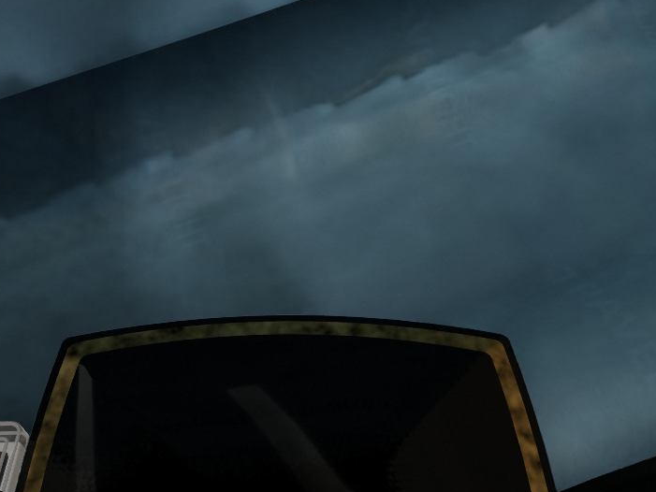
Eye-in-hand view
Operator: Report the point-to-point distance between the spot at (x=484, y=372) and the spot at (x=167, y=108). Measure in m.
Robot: 0.122 m
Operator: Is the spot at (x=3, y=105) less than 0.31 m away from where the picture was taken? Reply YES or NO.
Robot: YES
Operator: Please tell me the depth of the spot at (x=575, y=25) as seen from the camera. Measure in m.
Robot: 0.220 m
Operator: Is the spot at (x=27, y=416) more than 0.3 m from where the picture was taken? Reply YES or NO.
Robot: NO
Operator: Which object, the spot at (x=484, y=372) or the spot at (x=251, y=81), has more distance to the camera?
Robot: The spot at (x=251, y=81)
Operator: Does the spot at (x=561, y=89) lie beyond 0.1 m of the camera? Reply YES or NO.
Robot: YES
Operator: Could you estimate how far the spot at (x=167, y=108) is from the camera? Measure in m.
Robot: 0.193 m
